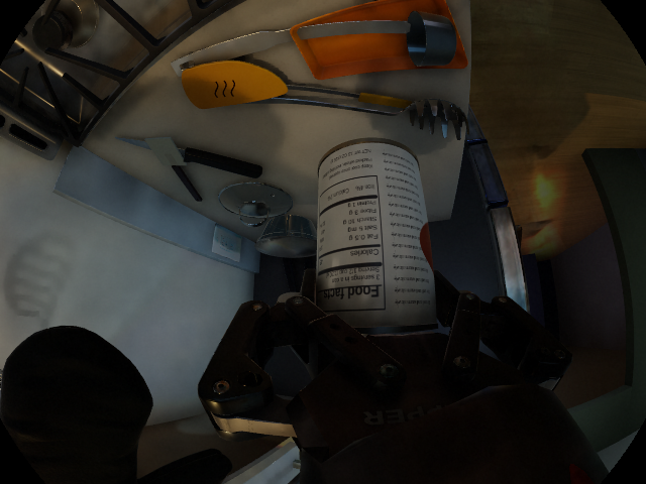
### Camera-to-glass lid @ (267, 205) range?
About 541 mm

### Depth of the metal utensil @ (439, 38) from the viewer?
About 155 mm

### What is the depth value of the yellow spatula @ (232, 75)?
About 228 mm

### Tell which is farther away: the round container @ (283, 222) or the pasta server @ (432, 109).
The round container

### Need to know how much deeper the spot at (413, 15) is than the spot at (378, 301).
About 53 mm

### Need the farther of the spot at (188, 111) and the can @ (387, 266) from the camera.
The spot at (188, 111)

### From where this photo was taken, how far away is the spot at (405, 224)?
About 128 mm

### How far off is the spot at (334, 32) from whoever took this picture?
About 198 mm

